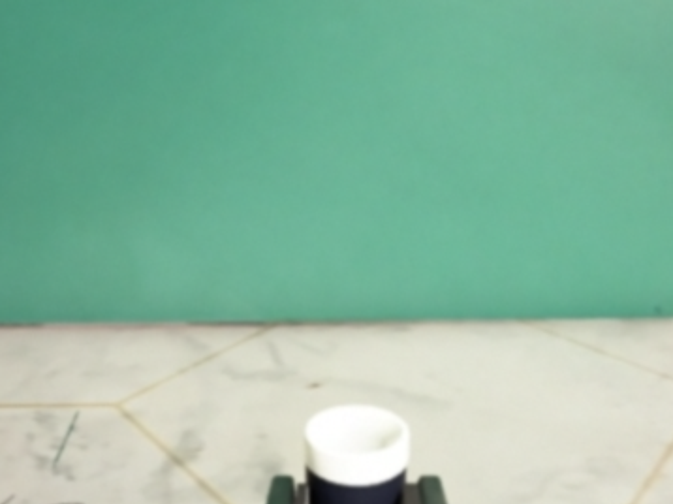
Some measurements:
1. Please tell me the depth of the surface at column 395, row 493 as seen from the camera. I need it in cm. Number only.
16.1
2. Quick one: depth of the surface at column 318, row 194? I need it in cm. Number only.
39.7
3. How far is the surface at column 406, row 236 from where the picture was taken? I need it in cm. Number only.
39.9
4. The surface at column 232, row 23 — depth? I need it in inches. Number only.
15.1
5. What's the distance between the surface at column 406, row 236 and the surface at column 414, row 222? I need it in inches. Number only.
0.3
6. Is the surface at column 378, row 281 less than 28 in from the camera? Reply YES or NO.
YES.
